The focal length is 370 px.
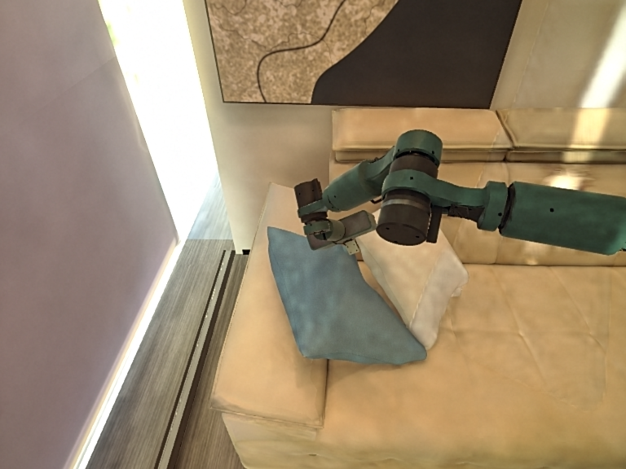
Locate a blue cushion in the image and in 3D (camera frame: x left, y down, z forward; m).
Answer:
(321, 309), at (-0.021, 0.183, 0.920)

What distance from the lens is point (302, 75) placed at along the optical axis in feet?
4.371

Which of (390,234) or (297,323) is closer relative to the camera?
(390,234)

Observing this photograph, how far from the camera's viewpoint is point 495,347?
1.090 metres

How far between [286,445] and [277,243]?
1.776ft

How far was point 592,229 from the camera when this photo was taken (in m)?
0.389

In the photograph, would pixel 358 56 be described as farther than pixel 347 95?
No

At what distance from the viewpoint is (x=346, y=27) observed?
1.224m

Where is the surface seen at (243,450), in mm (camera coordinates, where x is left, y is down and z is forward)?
(194, 603, 1044)

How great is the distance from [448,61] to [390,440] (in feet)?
3.914

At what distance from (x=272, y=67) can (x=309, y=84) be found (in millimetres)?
140

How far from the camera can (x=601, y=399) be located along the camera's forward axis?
0.971 m

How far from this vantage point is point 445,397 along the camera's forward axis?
985 mm

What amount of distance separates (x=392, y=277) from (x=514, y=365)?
422 mm

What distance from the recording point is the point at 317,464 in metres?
1.073

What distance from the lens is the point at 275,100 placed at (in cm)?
139.8

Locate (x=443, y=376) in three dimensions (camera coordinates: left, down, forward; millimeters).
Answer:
(-355, 388, 1023)
